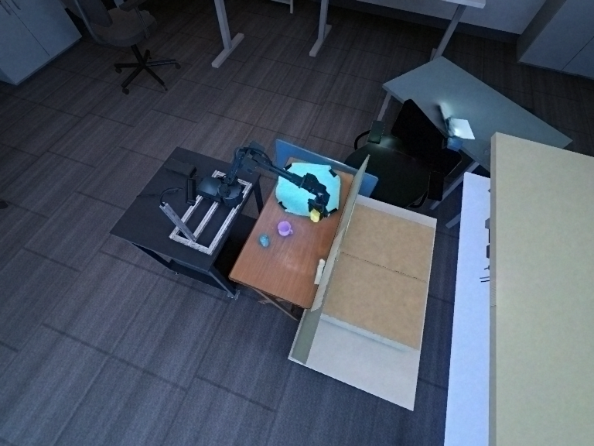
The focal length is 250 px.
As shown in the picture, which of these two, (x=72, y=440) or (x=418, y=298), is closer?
(x=418, y=298)

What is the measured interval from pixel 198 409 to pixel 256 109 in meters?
2.358

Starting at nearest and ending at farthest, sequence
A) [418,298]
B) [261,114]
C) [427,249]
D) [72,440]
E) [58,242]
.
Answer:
[418,298] < [427,249] < [72,440] < [58,242] < [261,114]

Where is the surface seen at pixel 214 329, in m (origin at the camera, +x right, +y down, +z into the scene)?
(-0.502, 0.649, 1.532)

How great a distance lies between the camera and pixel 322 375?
1.438 m

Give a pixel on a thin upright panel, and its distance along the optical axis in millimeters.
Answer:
(332,259), 914 millimeters

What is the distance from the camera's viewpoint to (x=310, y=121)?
93.34 inches

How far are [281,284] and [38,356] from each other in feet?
5.209

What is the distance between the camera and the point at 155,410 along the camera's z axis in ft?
4.409

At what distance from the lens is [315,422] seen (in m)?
1.341

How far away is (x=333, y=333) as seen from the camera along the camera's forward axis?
100.4 centimetres

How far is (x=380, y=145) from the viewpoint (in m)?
1.659

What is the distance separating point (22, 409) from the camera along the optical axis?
1331 millimetres

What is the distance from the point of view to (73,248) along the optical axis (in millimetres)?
1738

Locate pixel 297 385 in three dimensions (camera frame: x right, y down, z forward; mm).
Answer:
(2, 912, 1414)

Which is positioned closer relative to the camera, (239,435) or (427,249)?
(427,249)

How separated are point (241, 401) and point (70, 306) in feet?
3.989

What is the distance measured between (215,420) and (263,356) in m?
0.382
